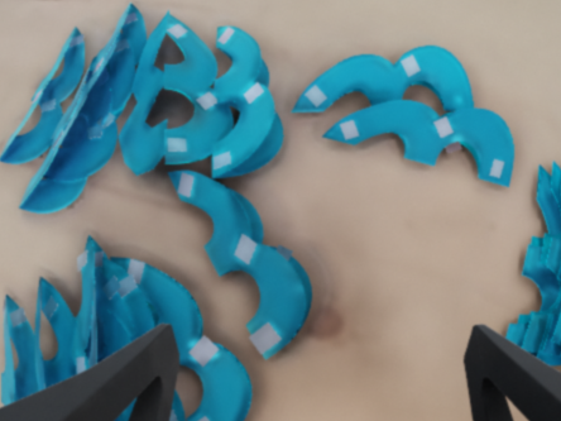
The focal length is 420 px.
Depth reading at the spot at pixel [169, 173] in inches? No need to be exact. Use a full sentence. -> The distance from the camera to the spot at pixel [169, 173] comes out to 8 inches.
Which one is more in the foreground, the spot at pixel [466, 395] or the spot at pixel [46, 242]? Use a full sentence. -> Weighing the spot at pixel [466, 395] against the spot at pixel [46, 242] for camera distance, the nearer is the spot at pixel [466, 395].
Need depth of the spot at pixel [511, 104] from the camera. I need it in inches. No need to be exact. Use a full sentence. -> The spot at pixel [511, 104] appears at a camera distance of 8 inches.
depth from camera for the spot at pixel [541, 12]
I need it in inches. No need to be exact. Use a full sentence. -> In this image, the depth of the spot at pixel [541, 12] is roughly 9 inches.
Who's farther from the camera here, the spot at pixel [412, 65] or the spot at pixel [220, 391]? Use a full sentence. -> Between the spot at pixel [220, 391] and the spot at pixel [412, 65], the one that lies farther from the camera is the spot at pixel [412, 65].
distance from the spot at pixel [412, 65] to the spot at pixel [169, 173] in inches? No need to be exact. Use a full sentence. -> The Euclidean distance from the spot at pixel [412, 65] to the spot at pixel [169, 173] measures 5 inches.
